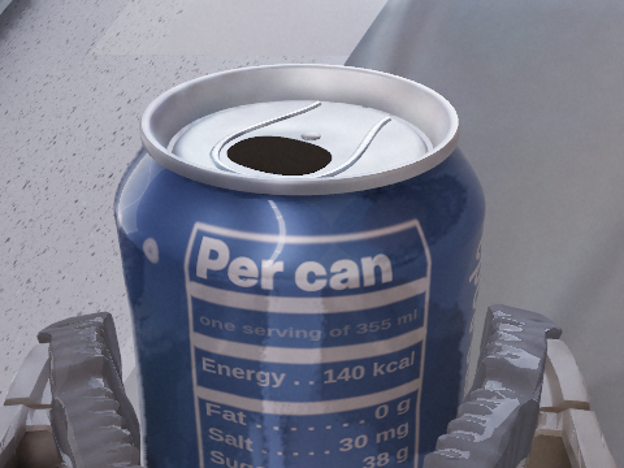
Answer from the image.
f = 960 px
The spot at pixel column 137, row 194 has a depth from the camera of 16 centimetres.
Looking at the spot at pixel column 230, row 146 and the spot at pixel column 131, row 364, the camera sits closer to the spot at pixel column 230, row 146.
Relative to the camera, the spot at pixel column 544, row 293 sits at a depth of 31 centimetres.
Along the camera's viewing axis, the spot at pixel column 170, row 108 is 17 centimetres out.
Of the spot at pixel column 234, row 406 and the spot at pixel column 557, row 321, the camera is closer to the spot at pixel column 234, row 406.
